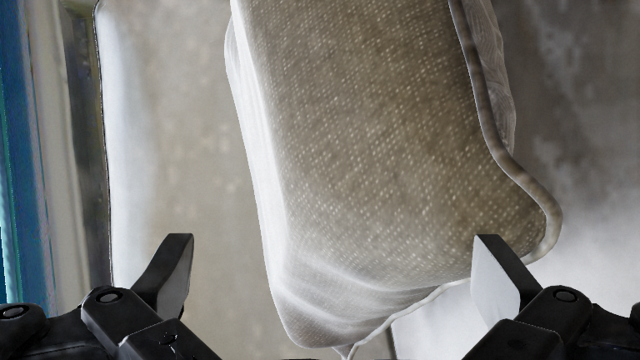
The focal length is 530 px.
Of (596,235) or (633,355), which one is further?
(596,235)

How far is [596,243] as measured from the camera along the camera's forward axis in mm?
303

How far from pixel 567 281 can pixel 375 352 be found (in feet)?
1.700

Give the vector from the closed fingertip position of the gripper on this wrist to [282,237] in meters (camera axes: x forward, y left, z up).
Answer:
(0.158, 0.027, -0.015)

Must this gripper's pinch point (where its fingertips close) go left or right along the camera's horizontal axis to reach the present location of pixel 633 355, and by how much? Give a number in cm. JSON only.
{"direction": "right", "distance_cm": 6.0}

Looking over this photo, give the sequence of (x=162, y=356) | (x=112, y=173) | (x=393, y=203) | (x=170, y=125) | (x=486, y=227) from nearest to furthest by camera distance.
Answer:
(x=162, y=356) < (x=486, y=227) < (x=393, y=203) < (x=170, y=125) < (x=112, y=173)

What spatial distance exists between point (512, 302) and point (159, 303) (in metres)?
0.085

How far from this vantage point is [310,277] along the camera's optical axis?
0.351m

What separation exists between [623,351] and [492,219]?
0.315ft

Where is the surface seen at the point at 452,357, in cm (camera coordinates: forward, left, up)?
(52.9, -13.3, -17.7)

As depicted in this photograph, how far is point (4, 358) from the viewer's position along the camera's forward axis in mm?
99

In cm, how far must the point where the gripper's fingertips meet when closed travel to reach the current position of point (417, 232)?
6.0

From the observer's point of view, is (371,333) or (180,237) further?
(371,333)

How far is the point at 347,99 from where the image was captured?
245 mm

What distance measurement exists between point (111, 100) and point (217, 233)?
0.329m

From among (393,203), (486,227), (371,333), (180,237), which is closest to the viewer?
(180,237)

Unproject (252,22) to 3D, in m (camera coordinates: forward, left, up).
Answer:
(0.304, 0.039, 0.091)

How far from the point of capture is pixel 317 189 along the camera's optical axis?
0.256m

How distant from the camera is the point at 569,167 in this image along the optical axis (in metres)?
0.314

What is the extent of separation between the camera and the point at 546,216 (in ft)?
0.648

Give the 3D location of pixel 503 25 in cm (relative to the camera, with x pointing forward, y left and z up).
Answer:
(35.0, -12.1, 10.2)

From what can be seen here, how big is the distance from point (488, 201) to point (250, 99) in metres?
0.245

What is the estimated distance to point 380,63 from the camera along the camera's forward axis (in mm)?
238

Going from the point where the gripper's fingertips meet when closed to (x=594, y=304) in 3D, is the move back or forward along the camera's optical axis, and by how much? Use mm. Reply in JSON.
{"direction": "back", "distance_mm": 53}

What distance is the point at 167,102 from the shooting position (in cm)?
88.5

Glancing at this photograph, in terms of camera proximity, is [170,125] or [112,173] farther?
[112,173]

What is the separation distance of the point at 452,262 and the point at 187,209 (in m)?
0.691
